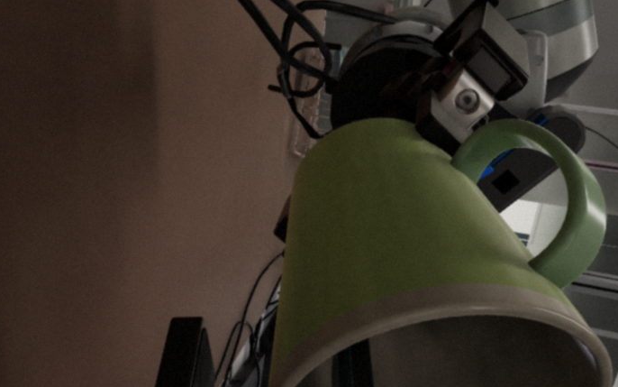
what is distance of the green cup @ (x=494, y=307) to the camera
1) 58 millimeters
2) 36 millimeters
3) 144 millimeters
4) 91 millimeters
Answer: 4)
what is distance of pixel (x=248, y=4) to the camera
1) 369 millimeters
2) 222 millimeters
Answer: 2)
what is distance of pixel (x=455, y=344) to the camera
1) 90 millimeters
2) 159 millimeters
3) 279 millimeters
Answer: 2)
